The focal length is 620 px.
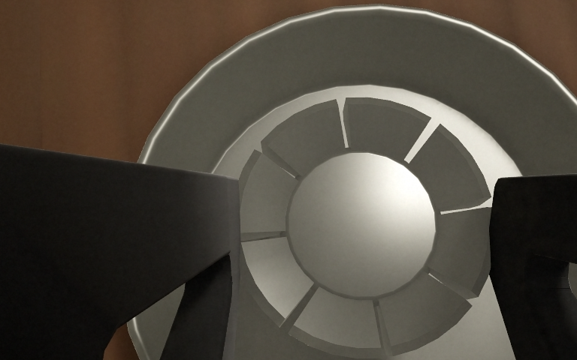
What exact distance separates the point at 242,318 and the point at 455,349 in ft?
0.150

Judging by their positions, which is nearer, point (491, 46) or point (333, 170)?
point (333, 170)

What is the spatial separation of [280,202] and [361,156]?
0.60 inches

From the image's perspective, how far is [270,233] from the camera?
97 mm

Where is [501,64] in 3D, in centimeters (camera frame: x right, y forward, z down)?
(4.4, 12.8, -2.4)

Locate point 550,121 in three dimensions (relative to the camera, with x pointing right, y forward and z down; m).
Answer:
(0.054, 0.128, -0.012)

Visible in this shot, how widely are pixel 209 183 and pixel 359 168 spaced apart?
0.137ft

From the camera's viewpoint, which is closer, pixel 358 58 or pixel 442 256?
pixel 442 256

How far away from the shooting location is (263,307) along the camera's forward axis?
3.60 inches

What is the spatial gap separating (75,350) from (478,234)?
0.248ft

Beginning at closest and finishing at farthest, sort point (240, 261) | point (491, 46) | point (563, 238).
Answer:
point (563, 238) < point (240, 261) < point (491, 46)

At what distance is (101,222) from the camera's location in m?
0.032

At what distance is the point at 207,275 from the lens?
0.262ft

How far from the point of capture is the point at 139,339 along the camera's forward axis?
11.3cm

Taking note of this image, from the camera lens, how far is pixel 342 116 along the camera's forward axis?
0.467 feet

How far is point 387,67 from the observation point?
5.51 inches

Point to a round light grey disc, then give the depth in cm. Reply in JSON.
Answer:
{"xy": [343, 236], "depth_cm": 9.6}

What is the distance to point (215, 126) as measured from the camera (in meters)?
0.135
